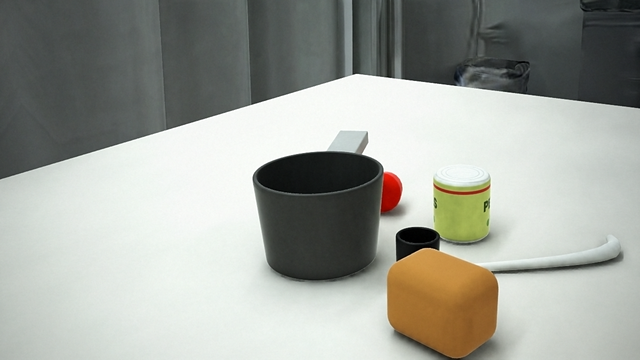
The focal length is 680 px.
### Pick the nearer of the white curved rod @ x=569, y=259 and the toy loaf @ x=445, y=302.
the toy loaf

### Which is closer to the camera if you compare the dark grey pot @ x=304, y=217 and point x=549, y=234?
the dark grey pot @ x=304, y=217

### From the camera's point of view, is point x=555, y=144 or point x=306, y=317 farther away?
point x=555, y=144

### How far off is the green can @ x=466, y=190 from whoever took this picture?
51.3 centimeters

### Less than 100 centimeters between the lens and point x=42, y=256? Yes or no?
yes

